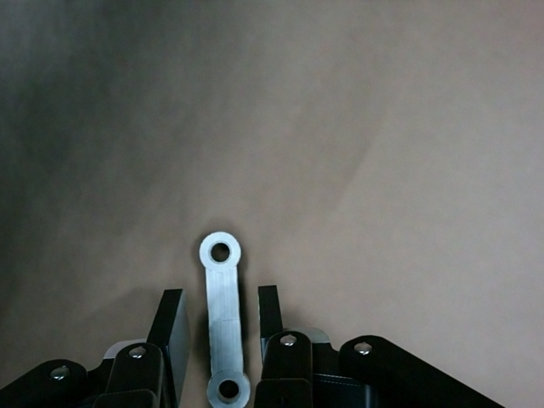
[INFO] the link located at (226, 368) / point (528, 264) distance: 127 mm.
[INFO] depth at point (528, 264): 189 mm.
[INFO] estimated depth of the link located at (226, 368): 172 mm.
[INFO] measured depth of point (33, 53): 192 mm.
[INFO] point (107, 135) z distance from camera: 188 mm.
[INFO] distance from camera to point (136, 118): 190 mm.
